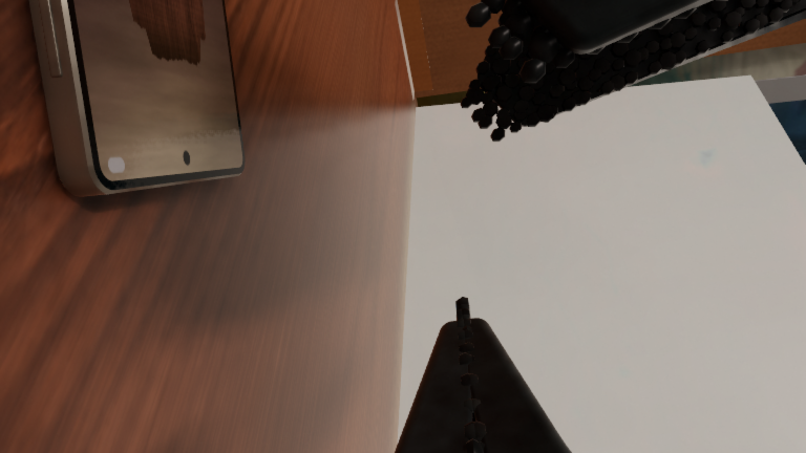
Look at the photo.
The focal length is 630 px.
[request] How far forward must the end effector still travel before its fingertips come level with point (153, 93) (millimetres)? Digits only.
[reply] 69
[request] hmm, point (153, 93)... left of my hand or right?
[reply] left
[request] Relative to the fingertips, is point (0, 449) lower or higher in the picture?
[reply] lower
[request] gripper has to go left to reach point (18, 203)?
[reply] yes
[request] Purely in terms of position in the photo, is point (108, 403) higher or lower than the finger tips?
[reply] lower
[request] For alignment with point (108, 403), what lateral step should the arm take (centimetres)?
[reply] left 7.2
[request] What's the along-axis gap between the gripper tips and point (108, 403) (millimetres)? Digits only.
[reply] 20
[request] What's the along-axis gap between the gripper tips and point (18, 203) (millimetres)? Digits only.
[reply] 27
